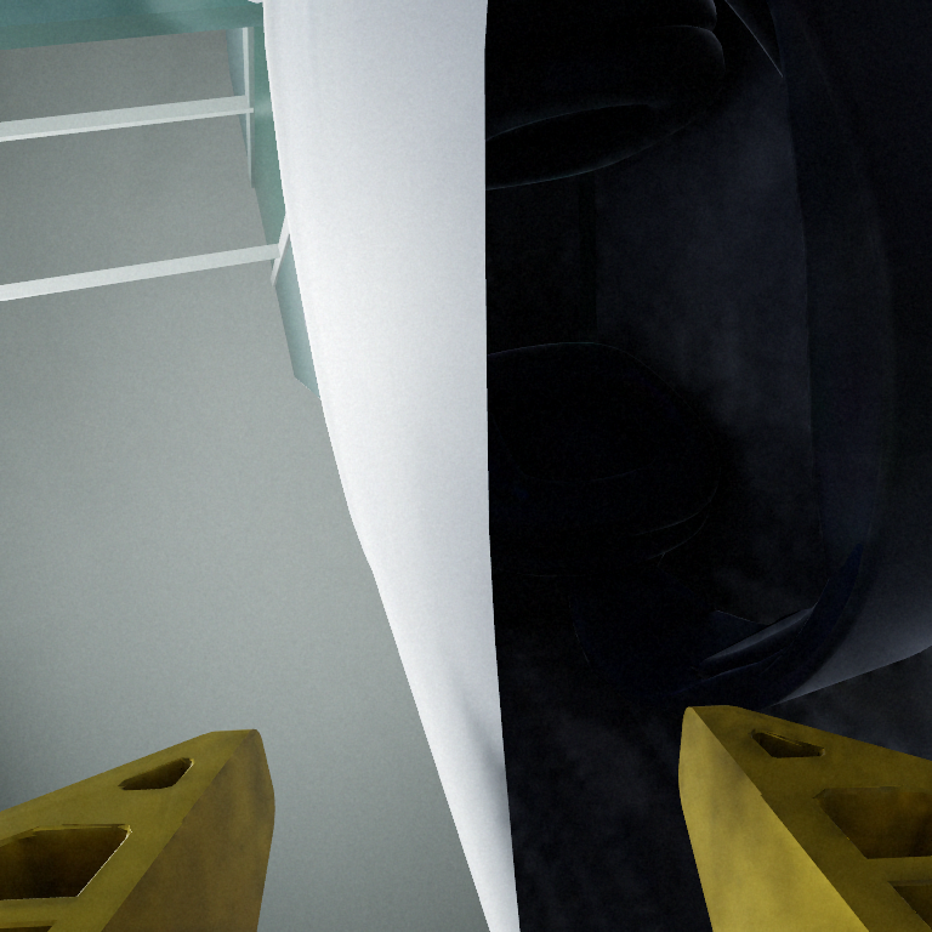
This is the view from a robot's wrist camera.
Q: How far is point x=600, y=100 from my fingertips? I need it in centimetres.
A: Approximately 15 centimetres.
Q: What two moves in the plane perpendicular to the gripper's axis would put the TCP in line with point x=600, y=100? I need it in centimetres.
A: It's 3 centimetres right and 6 centimetres up.
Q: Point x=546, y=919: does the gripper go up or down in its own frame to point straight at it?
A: Move down.
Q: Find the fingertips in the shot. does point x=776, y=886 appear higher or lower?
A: Point x=776, y=886 is lower in the shot.
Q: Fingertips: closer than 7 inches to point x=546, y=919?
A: Yes
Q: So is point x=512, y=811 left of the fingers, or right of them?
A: Going by the photo, right.
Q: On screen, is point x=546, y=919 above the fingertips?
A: No.
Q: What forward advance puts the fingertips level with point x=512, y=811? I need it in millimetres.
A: 72 millimetres forward.
